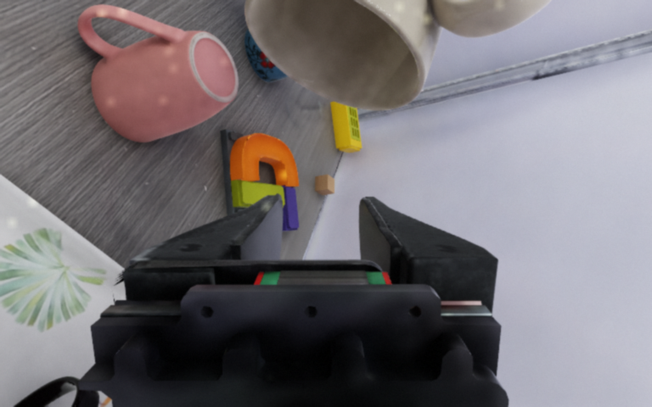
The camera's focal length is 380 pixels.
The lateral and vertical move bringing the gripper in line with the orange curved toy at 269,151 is 7.5 centimetres left and 0.3 centimetres up.
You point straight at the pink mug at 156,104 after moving 13.4 centimetres left and 5.8 centimetres up.
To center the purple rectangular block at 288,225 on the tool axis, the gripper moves 5.0 centimetres left and 9.8 centimetres down.
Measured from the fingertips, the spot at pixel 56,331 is 22.8 centimetres away.
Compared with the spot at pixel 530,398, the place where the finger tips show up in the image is higher.
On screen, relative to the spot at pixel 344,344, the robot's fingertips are higher.
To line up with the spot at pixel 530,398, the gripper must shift right.
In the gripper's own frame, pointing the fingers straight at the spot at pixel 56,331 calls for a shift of 18.8 centimetres left and 10.0 centimetres down.
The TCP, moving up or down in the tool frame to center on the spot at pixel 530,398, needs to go 21.9 centimetres down.
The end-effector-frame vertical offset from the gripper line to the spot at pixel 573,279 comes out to 13.4 centimetres down.
